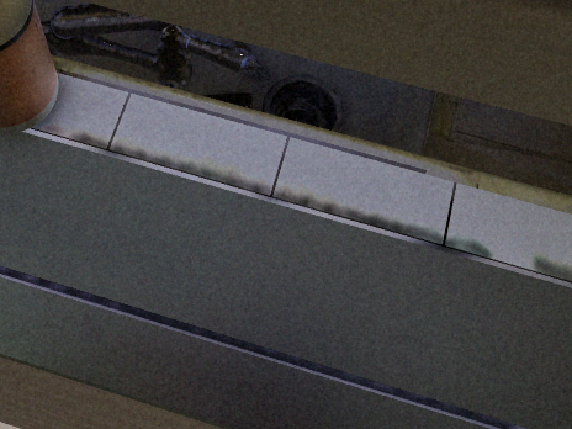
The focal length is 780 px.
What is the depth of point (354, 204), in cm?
49.1
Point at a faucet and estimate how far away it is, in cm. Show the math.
Location: (171, 36)
Edge pixels: (161, 34), (256, 66)
Size in pixels = √((256 − 161)² + (66 − 34)²) = 100 px
Physical size ≈ 8.2 cm
Depth = focal length × physical size ÷ size in pixels = 780 × 8.2 ÷ 100 = 64.0 cm
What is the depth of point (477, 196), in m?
0.494
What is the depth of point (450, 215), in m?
0.489
